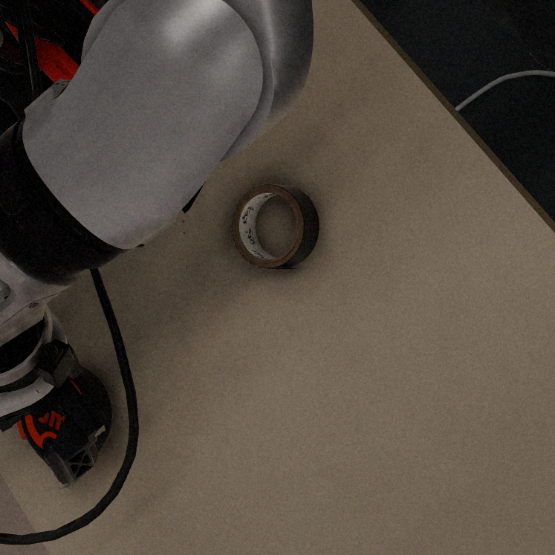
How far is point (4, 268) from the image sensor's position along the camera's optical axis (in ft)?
1.381

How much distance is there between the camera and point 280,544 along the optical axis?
629mm

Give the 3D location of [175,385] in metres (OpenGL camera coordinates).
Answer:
(-0.062, -0.066, -0.662)

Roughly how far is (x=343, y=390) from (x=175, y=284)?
12.6 centimetres

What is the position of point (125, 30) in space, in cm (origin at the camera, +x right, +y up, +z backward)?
(-5.2, 8.5, -37.2)

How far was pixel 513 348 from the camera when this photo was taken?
0.556m

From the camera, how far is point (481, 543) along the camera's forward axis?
56.9 centimetres

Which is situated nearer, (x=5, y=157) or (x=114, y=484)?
(x=5, y=157)

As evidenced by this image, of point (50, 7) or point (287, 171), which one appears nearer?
point (287, 171)

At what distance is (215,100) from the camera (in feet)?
1.234

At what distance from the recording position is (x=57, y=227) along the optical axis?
406mm

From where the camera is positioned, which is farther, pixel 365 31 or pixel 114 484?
pixel 365 31

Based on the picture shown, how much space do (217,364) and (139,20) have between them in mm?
309

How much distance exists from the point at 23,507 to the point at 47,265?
0.353m

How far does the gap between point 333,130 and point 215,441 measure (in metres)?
0.198

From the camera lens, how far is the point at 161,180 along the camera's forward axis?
393 mm

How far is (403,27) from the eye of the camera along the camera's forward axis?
1.410 m
